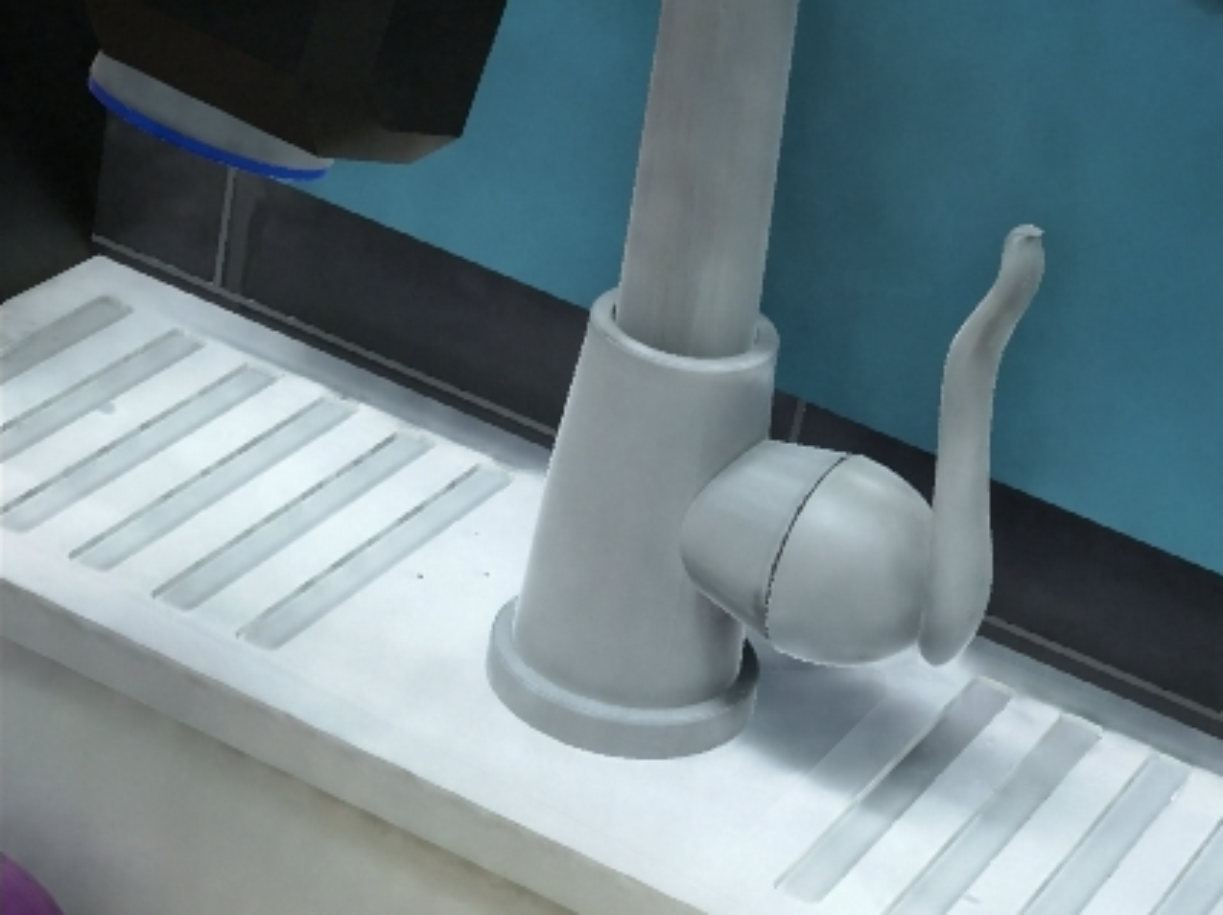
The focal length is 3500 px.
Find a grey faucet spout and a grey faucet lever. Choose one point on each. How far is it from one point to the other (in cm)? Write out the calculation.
Grey faucet spout: at (715, 286), depth: about 58.3 cm
Grey faucet lever: at (858, 594), depth: about 58.4 cm
Difference across the image: about 5.7 cm
Depth difference = 58.4 - 58.3 = 0.1 cm
Total distance = sqrt(difference across the image^2 + depth difference^2) = sqrt(5.7^2 + 0.1^2) = 5.7 cm
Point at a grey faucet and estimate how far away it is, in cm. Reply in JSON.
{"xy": [631, 657], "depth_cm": 60.9}
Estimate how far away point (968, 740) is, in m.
0.64
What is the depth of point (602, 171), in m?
0.63
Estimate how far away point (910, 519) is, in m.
0.59
